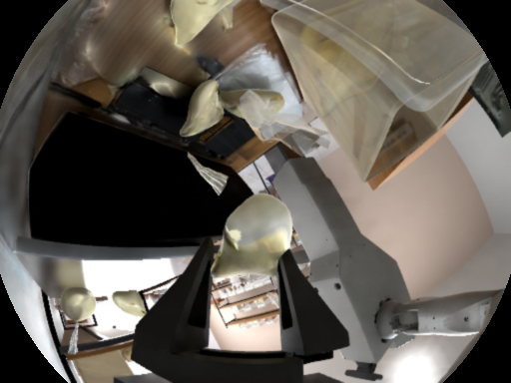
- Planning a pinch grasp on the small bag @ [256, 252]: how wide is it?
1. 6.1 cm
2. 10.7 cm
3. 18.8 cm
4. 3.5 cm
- 4.
